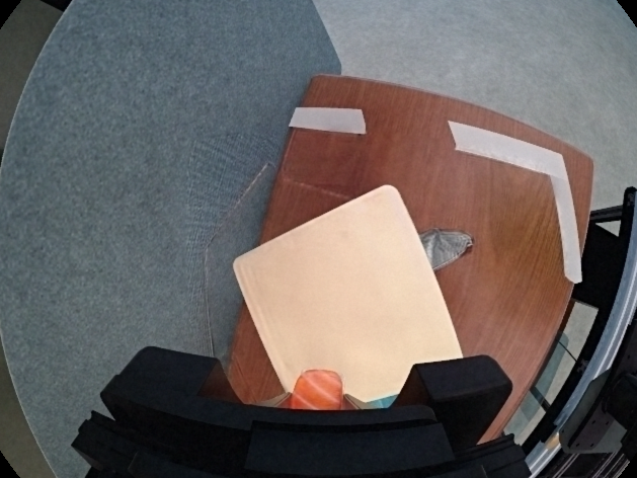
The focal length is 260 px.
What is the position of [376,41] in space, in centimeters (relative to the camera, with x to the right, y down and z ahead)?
(25.8, -88.8, 93.0)

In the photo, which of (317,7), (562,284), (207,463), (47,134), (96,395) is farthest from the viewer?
(317,7)

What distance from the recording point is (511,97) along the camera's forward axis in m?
0.753

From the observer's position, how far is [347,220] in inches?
7.28

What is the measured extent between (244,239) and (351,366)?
0.202 m

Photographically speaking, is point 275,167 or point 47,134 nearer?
point 47,134

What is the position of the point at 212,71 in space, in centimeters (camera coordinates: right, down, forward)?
(-8.9, -14.1, 17.8)

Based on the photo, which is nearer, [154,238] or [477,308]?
[154,238]

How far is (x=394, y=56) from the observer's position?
90.6 cm

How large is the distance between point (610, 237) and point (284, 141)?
0.661 meters

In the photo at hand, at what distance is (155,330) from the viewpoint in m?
0.209

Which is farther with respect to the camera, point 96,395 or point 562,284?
point 562,284

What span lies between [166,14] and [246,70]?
0.106m

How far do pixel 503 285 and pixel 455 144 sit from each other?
163mm

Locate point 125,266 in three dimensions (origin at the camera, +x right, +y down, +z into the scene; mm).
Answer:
(-149, 21, 164)

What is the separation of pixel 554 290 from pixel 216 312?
1.334ft

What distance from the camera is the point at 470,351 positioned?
0.241 metres

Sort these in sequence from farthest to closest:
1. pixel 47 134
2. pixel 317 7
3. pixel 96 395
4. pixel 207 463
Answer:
pixel 317 7 > pixel 96 395 > pixel 47 134 > pixel 207 463

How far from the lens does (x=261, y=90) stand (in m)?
0.246

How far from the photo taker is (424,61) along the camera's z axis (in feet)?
2.842

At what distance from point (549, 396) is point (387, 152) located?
1.245 m

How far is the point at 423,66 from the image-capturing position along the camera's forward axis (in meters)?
0.869

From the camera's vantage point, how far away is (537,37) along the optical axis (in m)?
0.675
